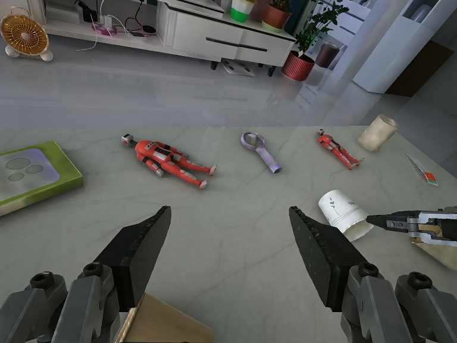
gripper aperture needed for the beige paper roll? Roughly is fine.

7 cm

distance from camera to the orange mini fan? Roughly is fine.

117 cm

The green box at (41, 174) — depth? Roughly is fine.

31 cm

